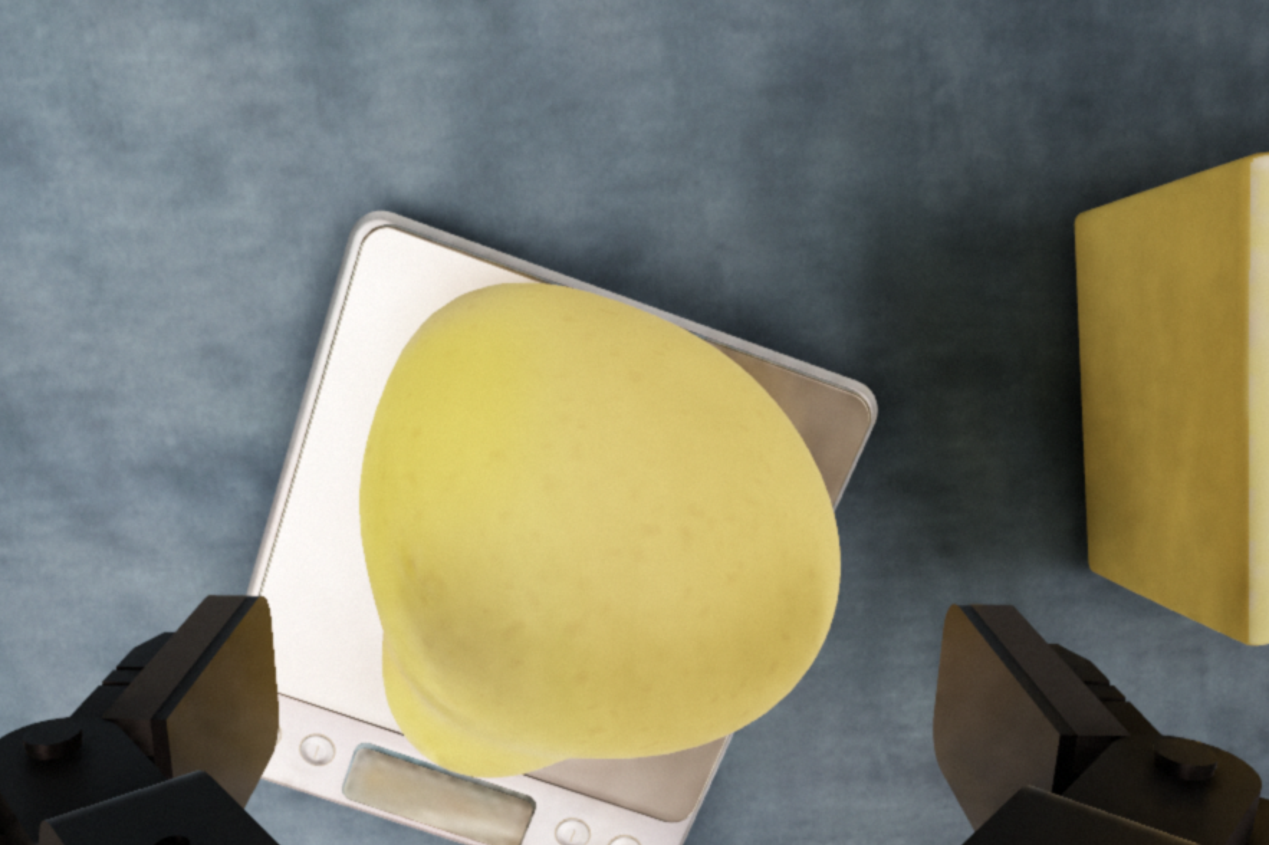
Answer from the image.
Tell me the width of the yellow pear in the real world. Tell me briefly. Something like 6.9 centimeters.
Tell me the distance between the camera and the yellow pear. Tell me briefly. About 15.3 centimeters from the camera.
